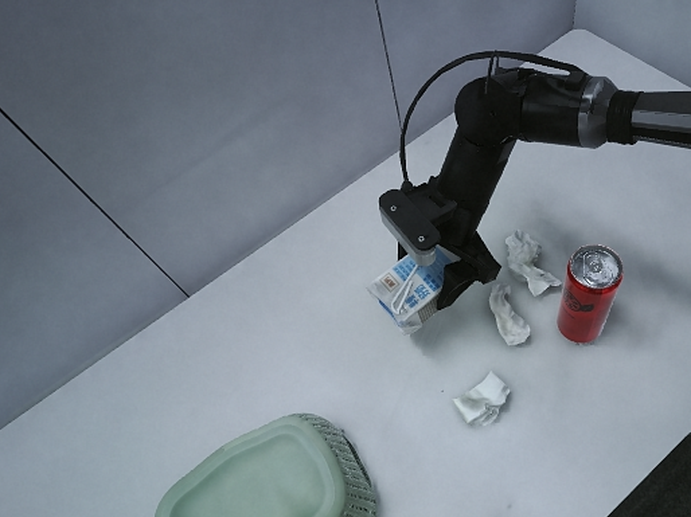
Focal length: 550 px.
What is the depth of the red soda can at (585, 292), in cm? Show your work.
Real span ~ 5.4 cm
Edge pixels: (563, 288), (614, 299)
Span in pixels = sqrt((614 - 563)**2 + (299 - 288)**2) = 52 px
Distance = focal length * real span / span in pixels = 550 * 5.4 / 52 = 57.1 cm
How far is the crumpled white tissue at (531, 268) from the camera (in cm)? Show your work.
Real span ~ 8.6 cm
Edge pixels: (511, 235), (543, 289)
Span in pixels = sqrt((543 - 511)**2 + (289 - 235)**2) = 63 px
Distance = focal length * real span / span in pixels = 550 * 8.6 / 63 = 75.1 cm
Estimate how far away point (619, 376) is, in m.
0.662
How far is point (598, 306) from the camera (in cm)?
59.5
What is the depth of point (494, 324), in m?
0.717
